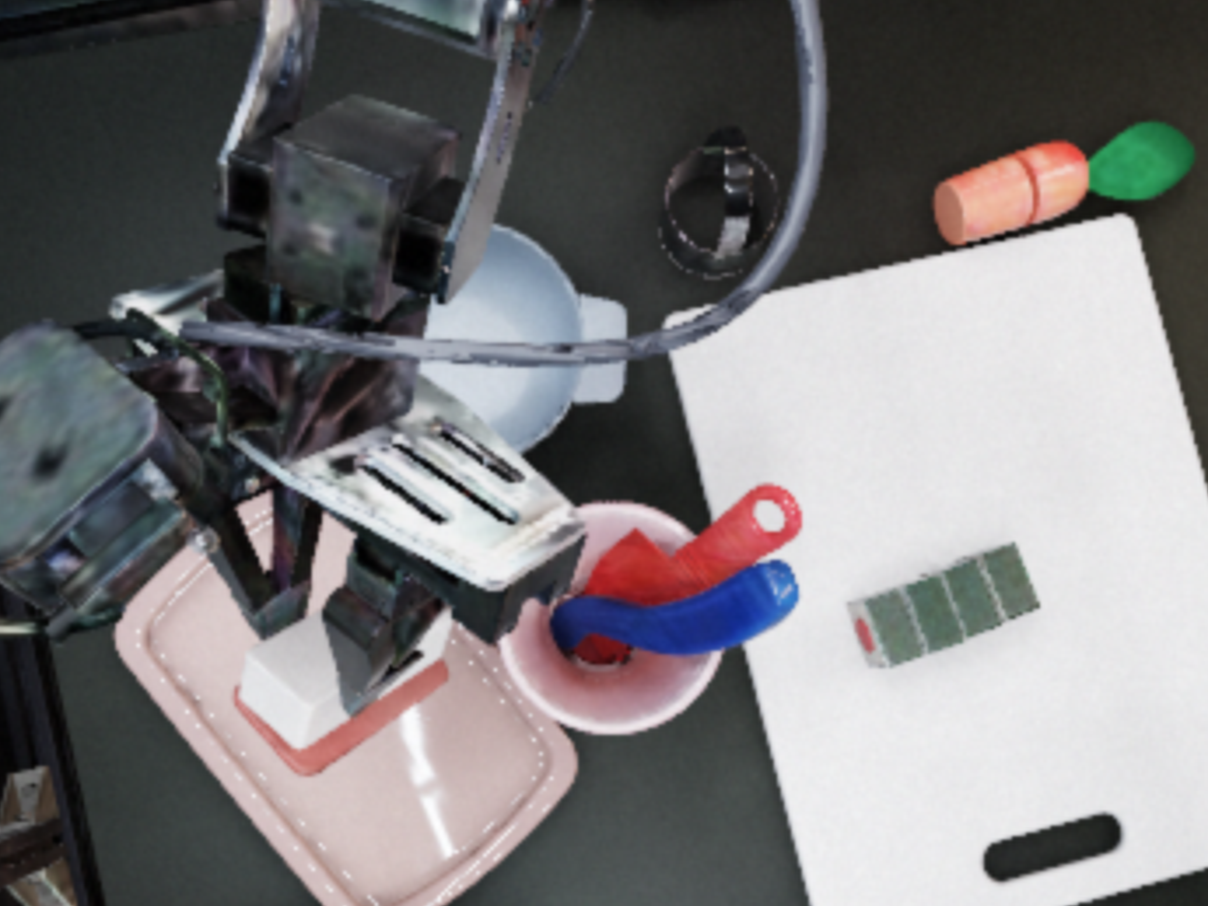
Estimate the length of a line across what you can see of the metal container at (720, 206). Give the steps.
True span ≈ 6.6 cm
Edge pixels: (672, 255), (763, 164)
Span in the image = √((763 − 672)² + (255 − 164)²) = 129 px
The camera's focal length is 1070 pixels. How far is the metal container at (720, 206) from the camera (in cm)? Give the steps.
Depth = focal length × true span ÷ span in the image = 1070 × 6.6 ÷ 129 = 54.7 cm
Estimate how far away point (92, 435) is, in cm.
21.7
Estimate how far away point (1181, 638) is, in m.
0.579
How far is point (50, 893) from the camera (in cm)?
51.4
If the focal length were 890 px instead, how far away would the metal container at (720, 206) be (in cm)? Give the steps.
Depth = focal length × true span ÷ span in the image = 890 × 6.6 ÷ 129 = 45.5 cm
